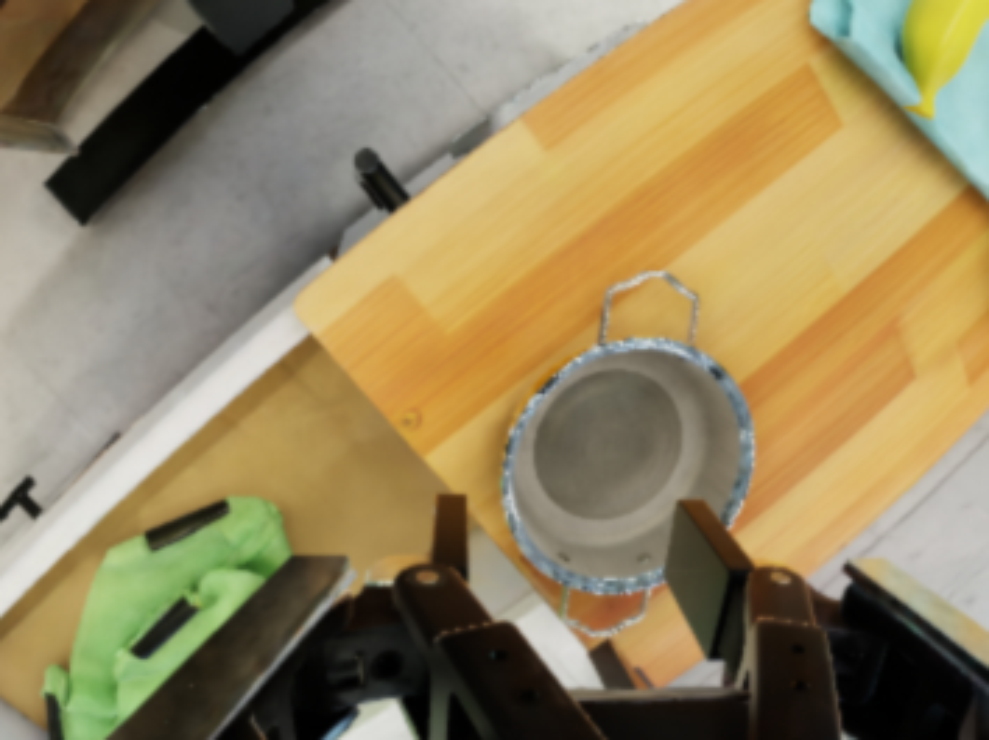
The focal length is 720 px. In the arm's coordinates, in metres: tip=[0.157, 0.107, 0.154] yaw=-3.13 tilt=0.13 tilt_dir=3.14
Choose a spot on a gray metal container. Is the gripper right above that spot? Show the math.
Gray metal container: at (576, 462)
Going straight down, the gripper lands at: (490, 403)
Offset right in the picture: about 0.036 m
Offset up in the picture: about -0.023 m
Picture right, in the arm's axes = (cos(yaw), sin(yaw)) = (cos(-3.13), sin(-3.13)) = (-1.000, -0.012)
Picture up, in the arm's axes = (-sin(yaw), cos(yaw)) = (0.012, -1.000)
Move = offset right * picture right + offset up * picture up = 0.036 * (-1.000, -0.012) + (-0.023) * (0.012, -1.000) = (-0.036, 0.023) m
Goal = tip + move = (0.157, 0.107) + (-0.036, 0.023) = (0.121, 0.130) m
Distance to move = sqrt((-0.036)^2 + 0.023^2) = 0.043 m
Lined up (within 0.02 m)? 0.043 >= 0.02, so no
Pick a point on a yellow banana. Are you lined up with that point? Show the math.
Yellow banana: at (951, 9)
Going straight down, the gripper lands at: (490, 403)
Offset right in the picture: about 0.177 m
Offset up in the picture: about 0.174 m
Picture right, in the arm's axes = (cos(yaw), sin(yaw)) = (cos(-3.13), sin(-3.13)) = (-1.000, -0.012)
Picture up, in the arm's axes = (-sin(yaw), cos(yaw)) = (0.012, -1.000)
Move = offset right * picture right + offset up * picture up = 0.177 * (-1.000, -0.012) + 0.174 * (0.012, -1.000) = (-0.175, -0.176) m
Goal = tip + move = (0.157, 0.107) + (-0.175, -0.176) = (-0.018, -0.069) m
Distance to move = sqrt((-0.175)^2 + (-0.176)^2) = 0.248 m
Lined up (within 0.02 m)? 0.248 >= 0.02, so no
